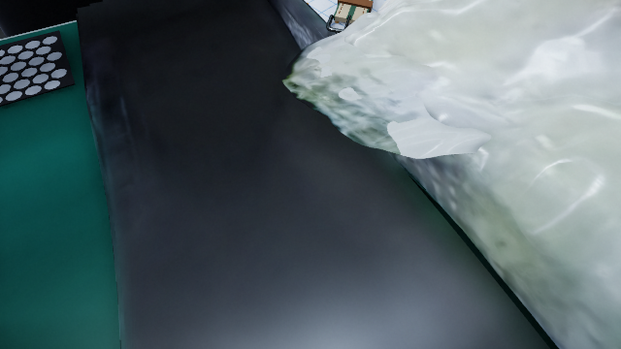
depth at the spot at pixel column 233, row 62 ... 0.280 m
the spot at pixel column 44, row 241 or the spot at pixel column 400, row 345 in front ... the spot at pixel column 400, row 345
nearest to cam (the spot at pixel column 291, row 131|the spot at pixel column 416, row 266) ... the spot at pixel column 416, row 266
